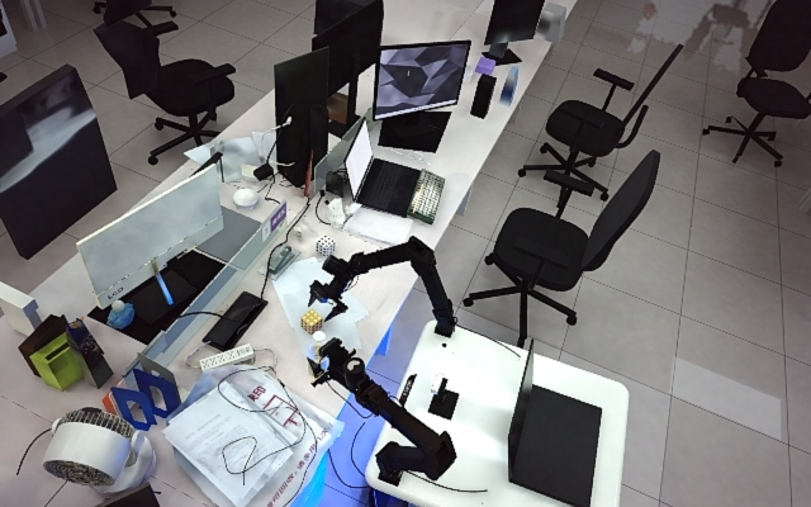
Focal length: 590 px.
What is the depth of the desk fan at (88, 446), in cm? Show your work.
Real size ~ 30.5 cm
Opposite edges: (50, 430), (150, 474)
Size in the image = sqrt((150 - 50)**2 + (474 - 430)**2) = 109 px
Distance from the camera = focal length * real size / size in the image = 590 * 30.5 / 109 = 165.1 cm
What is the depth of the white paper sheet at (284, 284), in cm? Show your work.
Real size ~ 13.0 cm
Opposite edges: (271, 280), (301, 291)
Size in the image = sqrt((301 - 271)**2 + (291 - 280)**2) = 32 px
Distance from the camera = focal length * real size / size in the image = 590 * 13.0 / 32 = 239.7 cm
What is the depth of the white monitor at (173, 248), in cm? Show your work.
Real size ~ 52.8 cm
Opposite edges: (93, 295), (222, 221)
Size in the image = sqrt((222 - 93)**2 + (295 - 221)**2) = 149 px
Distance from the camera = focal length * real size / size in the image = 590 * 52.8 / 149 = 209.1 cm
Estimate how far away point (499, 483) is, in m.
1.895
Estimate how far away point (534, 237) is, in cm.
308.4
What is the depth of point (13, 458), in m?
1.761
